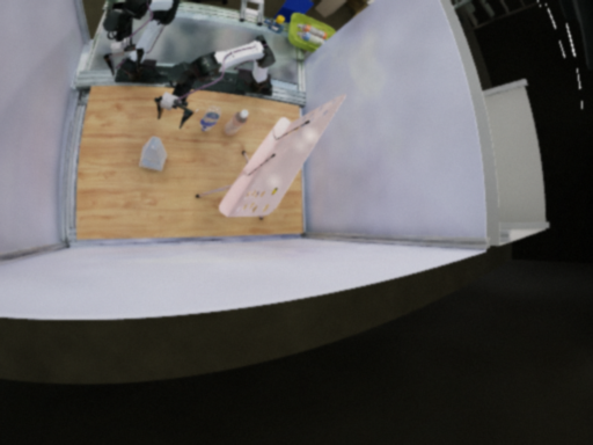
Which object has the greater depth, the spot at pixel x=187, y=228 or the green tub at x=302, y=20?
green tub at x=302, y=20
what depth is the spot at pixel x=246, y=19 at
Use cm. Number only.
122
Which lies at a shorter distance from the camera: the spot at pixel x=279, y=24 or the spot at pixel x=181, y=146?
spot at pixel x=181, y=146
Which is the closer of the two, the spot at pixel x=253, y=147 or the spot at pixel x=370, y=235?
spot at pixel x=370, y=235
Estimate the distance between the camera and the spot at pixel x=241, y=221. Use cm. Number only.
122
